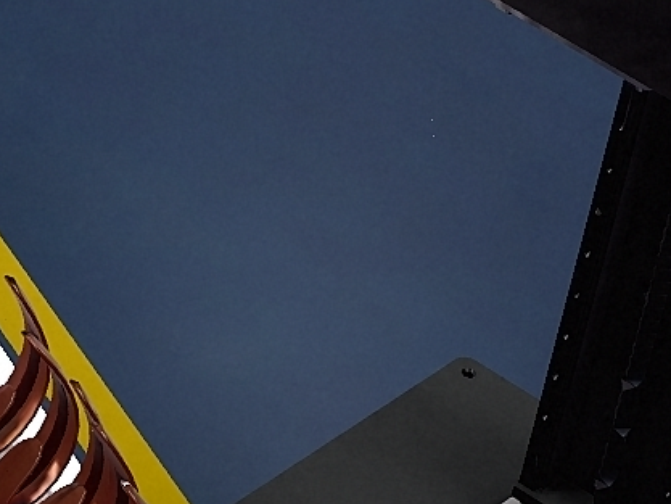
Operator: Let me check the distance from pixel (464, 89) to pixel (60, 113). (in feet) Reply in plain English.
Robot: distance from pixel (464, 89) to pixel (60, 113) is roughly 1.4 feet
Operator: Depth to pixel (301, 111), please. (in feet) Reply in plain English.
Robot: The camera depth at pixel (301, 111) is 18.7 feet.
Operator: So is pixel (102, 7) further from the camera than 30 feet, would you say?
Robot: No
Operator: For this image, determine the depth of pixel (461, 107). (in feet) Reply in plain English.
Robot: The estimated depth of pixel (461, 107) from the camera is 18.9 feet.
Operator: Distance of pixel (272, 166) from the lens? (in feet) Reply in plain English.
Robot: The image puts pixel (272, 166) at a depth of 18.4 feet.
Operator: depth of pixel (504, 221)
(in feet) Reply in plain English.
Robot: From the lens, pixel (504, 221) is about 18.4 feet away.
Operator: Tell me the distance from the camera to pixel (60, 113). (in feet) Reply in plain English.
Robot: Pixel (60, 113) is at a depth of 18.4 feet.
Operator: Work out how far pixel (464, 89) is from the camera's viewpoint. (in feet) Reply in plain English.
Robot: The distance from the camera to pixel (464, 89) is 19.0 feet.
